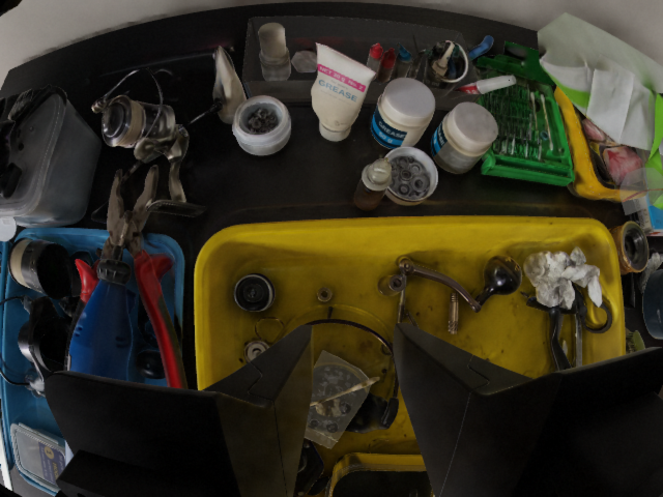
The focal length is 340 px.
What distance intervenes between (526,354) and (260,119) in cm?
31.5

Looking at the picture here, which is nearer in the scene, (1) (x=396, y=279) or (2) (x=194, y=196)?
(1) (x=396, y=279)

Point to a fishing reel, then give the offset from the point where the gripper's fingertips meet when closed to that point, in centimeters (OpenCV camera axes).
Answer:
[136, 127], offset (-14.7, -11.6, 9.9)

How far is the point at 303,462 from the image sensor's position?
0.225 m

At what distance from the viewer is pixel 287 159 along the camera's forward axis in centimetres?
28.6

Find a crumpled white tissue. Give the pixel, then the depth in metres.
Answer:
[545,279], 0.251 metres

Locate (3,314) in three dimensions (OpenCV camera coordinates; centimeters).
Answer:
(-30.7, 6.2, 21.0)

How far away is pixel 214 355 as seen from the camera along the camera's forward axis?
0.219 meters

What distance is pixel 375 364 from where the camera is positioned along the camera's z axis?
0.255 m

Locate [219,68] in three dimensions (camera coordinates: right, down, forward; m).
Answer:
(-0.087, -0.139, 0.229)

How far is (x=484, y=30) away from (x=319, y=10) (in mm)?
209

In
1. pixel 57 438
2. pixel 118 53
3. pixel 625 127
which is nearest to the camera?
pixel 57 438

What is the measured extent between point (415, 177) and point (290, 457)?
256 mm

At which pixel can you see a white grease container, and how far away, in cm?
(393, 140), 27.6 cm

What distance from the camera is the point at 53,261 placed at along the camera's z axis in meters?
0.235

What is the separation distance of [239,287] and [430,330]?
0.154 meters

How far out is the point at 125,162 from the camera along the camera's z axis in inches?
10.91

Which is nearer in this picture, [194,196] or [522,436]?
[522,436]

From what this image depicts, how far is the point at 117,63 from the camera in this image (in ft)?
0.986

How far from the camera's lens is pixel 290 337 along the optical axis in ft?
0.300
